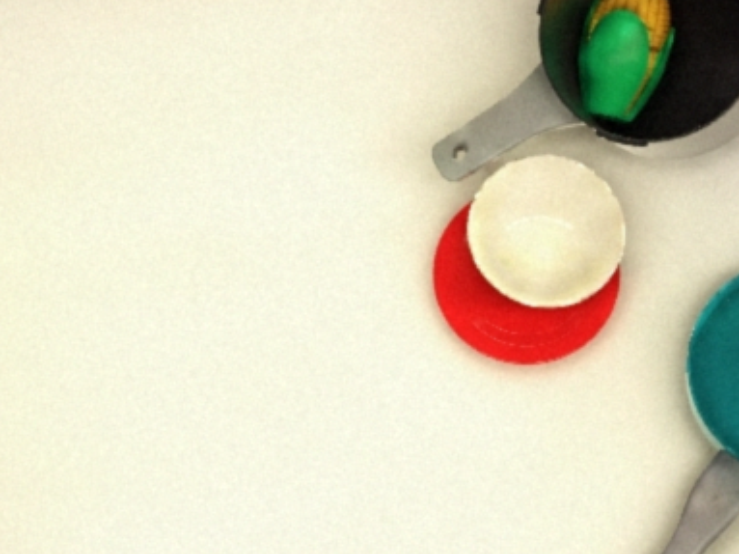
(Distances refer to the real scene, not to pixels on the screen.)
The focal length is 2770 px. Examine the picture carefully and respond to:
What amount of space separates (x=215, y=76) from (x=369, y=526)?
257mm

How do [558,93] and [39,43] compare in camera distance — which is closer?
[558,93]

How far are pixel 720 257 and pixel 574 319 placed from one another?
84 mm

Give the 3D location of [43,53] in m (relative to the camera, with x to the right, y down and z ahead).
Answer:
(-0.175, -0.120, 1.487)

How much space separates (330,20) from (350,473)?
0.809 ft

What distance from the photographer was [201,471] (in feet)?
4.68

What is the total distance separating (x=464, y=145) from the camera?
1408 mm

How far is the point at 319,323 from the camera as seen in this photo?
1.44 meters

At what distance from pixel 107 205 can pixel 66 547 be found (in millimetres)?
183

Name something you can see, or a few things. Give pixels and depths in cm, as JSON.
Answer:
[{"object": "cream round dish", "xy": [541, 207], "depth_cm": 144.4}, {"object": "toy corn", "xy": [618, 33], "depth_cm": 142.4}]

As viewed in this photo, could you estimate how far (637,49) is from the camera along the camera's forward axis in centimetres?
142.3

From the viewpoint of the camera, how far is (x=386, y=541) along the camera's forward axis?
1.41m

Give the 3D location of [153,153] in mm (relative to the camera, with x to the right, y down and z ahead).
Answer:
(-115, -66, 1471)

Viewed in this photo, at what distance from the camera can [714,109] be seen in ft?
4.77

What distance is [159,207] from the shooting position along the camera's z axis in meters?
1.46

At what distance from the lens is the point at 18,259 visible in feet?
4.79
